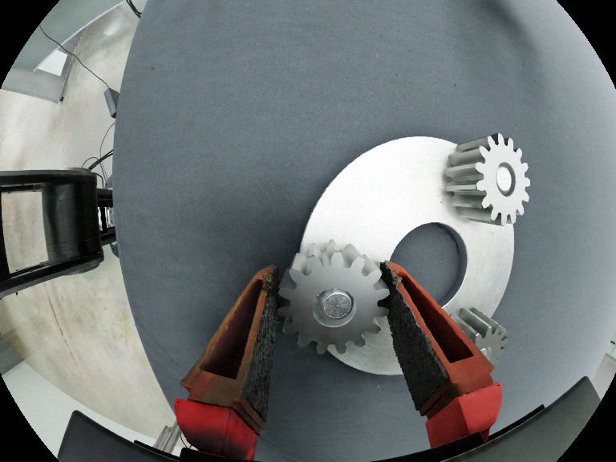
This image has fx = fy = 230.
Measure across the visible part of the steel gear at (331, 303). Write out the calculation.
Physical span: about 3.9 cm
Endpoints: (316, 341), (355, 247)
Span in pixels = sqrt((355 - 316)^2 + (341 - 247)^2) = 102 px
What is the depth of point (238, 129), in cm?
10.5
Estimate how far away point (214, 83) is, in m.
0.101
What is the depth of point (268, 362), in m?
0.065
